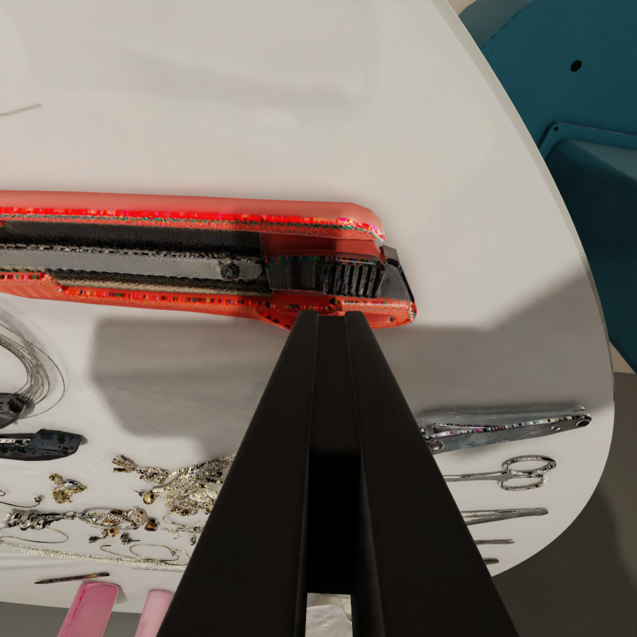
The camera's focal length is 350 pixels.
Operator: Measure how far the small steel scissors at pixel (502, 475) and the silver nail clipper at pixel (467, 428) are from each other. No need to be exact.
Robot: 7 cm.
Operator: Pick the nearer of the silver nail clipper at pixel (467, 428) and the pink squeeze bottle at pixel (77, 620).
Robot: The silver nail clipper.
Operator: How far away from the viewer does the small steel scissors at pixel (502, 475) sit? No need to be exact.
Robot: 21 cm.
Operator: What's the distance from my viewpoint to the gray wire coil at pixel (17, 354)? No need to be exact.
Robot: 14 cm.
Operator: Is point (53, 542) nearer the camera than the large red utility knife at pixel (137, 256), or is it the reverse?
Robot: The large red utility knife at pixel (137, 256).
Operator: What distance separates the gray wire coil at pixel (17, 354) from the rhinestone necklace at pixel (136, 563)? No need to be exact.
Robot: 36 cm.
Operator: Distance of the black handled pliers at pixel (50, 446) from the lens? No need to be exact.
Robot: 18 cm.
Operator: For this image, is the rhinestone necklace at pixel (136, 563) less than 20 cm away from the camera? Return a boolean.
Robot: False
